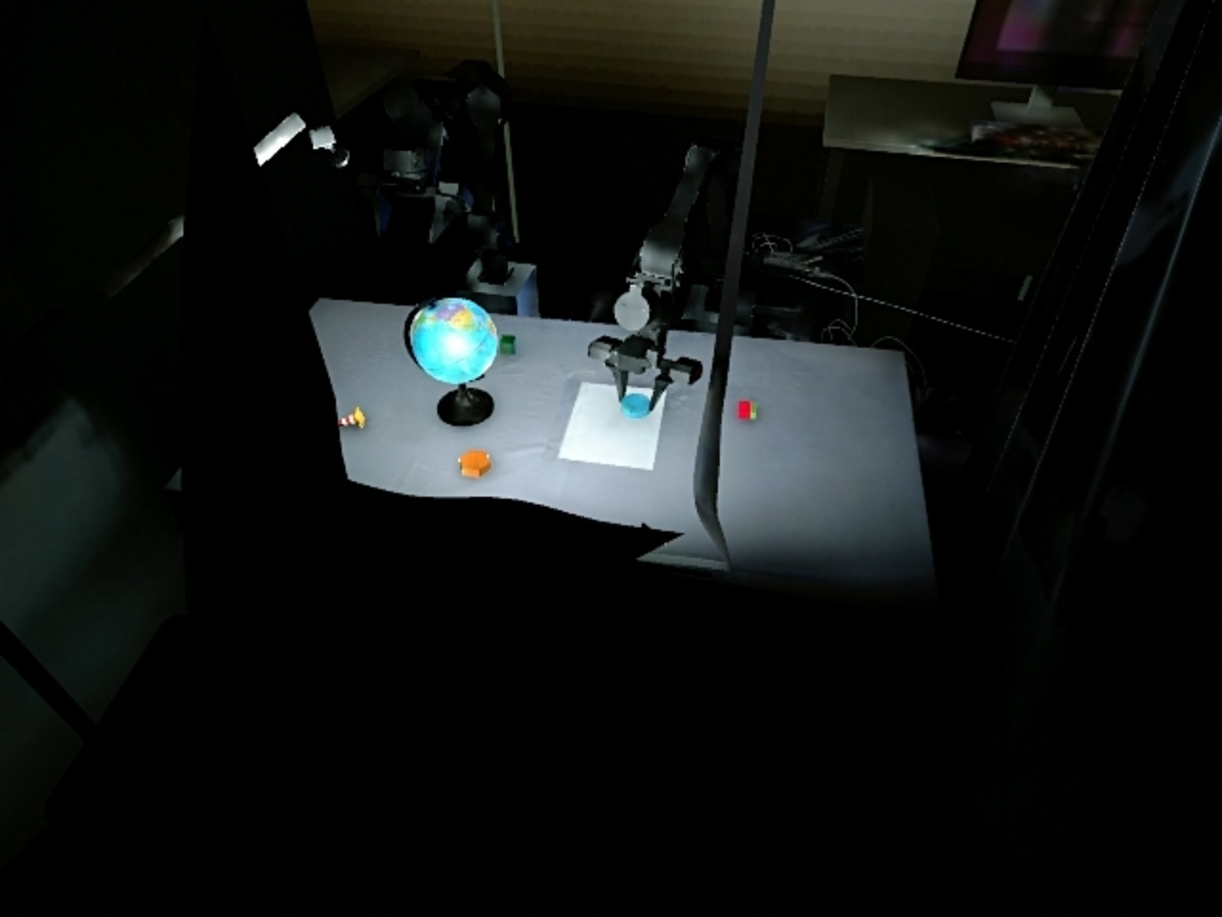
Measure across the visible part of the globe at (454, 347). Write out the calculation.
Physical size ≈ 23.4 cm
Endpoints: (431, 297), (488, 418)
Apparent size = √((488 − 431)² + (418 − 297)²) = 134 px
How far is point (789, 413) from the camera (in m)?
1.380
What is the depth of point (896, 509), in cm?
121.0
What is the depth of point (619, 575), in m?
1.139
